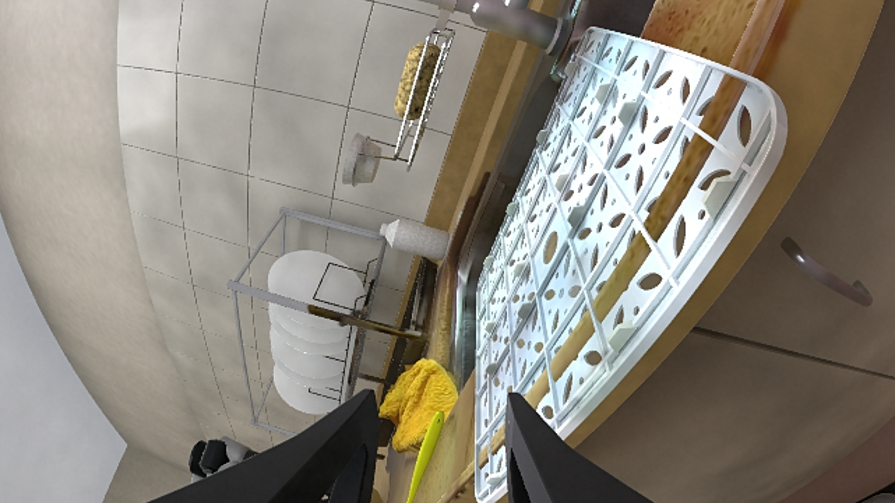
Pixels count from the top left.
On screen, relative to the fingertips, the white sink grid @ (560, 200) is higher.
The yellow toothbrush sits 333mm from the gripper's fingertips.
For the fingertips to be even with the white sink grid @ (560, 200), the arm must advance 141mm.
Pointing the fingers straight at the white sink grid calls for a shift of 59mm to the right and 25mm up.
